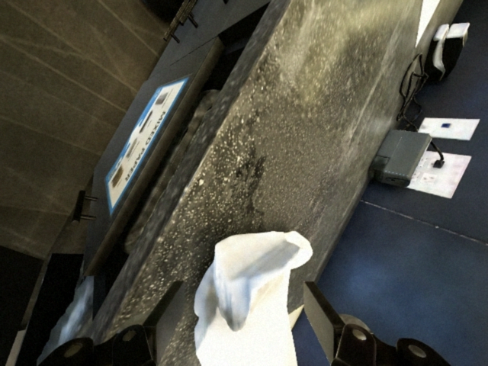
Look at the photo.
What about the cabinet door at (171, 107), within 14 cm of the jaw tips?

Nope

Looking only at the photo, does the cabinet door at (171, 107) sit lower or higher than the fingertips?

In the photo, the cabinet door at (171, 107) appears higher than the fingertips.

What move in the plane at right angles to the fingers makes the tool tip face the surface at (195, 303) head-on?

Approximately 4.3 cm to the left and 2.7 cm down.

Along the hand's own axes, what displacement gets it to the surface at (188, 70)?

The hand-frame displacement from the fingertips to the surface at (188, 70) is 10.6 cm to the left, 29.5 cm up and 17.7 cm forward.

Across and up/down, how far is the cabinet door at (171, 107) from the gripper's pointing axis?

The sideways and vertical offset from the gripper's axis to the cabinet door at (171, 107) is 12.8 cm to the left and 21.4 cm up.

